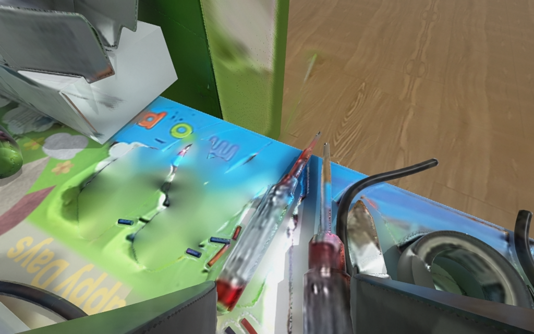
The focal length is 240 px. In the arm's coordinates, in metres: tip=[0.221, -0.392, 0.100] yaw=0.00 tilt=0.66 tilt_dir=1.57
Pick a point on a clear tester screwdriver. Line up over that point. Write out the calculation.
Clear tester screwdriver: pixel (270, 207)
Going straight down, the gripper lands at: (276, 317)
Error right in the picture ~ -0.003 m
Error up in the picture ~ 0.053 m
Picture right, in the arm's axes = (cos(yaw), sin(yaw)) = (cos(0.00), sin(0.00)) = (1.000, 0.000)
Picture up, in the arm's axes = (-sin(yaw), cos(yaw)) = (0.000, 1.000)
Move = error right * picture right + error up * picture up = -0.003 * (1.000, 0.000) + 0.053 * (0.000, 1.000) = (-0.003, 0.053) m
Target = tip + move = (0.221, -0.392) + (-0.003, 0.053) = (0.218, -0.339) m
Distance to move = sqrt((-0.003)**2 + 0.053**2) = 0.053 m
Lined up before moving (within 0.02 m)? 0.053 >= 0.02, so no
